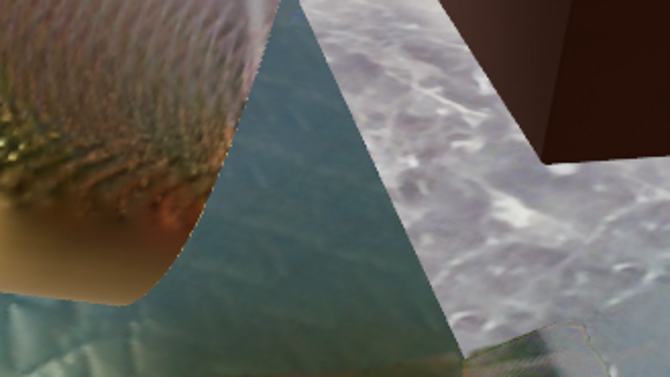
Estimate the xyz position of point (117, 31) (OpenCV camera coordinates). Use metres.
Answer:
(-0.060, -0.043, 0.444)

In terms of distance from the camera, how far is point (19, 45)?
17.23 inches

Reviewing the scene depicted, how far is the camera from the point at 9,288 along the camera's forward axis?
1.724 feet

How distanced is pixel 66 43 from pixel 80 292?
11.4 centimetres

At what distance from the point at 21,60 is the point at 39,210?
5.5 cm

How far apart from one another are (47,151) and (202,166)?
0.046 metres

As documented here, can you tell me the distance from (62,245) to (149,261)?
0.096ft

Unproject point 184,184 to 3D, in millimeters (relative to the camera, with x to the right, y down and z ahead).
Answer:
(-45, -1, 480)

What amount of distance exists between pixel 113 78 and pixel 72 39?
0.057 feet

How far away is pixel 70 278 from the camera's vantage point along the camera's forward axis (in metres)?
0.513

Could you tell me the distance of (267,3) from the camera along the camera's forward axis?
0.453m

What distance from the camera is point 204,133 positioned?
0.470 m

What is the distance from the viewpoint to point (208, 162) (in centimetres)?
47.7

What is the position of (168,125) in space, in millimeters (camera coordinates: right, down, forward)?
(-48, -18, 465)

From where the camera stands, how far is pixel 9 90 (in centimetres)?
44.5

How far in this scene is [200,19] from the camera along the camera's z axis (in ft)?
1.473

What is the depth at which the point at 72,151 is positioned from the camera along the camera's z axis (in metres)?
0.463
